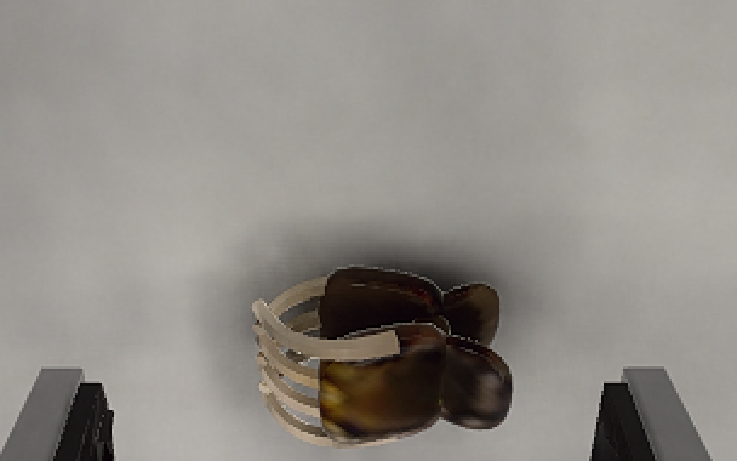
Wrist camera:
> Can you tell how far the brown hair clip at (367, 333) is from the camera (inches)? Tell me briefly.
Depth: 4.2 in.
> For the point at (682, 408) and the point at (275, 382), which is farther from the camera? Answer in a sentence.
I'd go with the point at (275, 382).
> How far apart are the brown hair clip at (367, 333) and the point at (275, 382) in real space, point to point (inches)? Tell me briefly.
0.6 in or so.
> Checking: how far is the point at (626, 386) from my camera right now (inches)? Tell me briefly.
Looks like 3.9 in.
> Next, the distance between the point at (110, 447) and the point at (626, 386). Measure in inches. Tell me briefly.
~2.0 in
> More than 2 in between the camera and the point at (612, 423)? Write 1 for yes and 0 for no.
1
